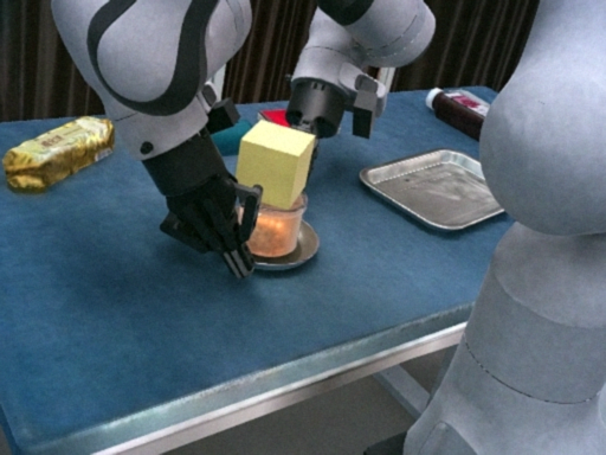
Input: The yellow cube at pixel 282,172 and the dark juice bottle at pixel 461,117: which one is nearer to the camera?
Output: the yellow cube
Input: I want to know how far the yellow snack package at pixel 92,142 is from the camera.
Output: 989 millimetres
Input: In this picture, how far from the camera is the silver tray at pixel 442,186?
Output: 1139 millimetres
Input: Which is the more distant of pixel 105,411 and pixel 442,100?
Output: pixel 442,100
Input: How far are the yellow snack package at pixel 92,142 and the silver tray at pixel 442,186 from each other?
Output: 526 millimetres
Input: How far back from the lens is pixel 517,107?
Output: 397 millimetres
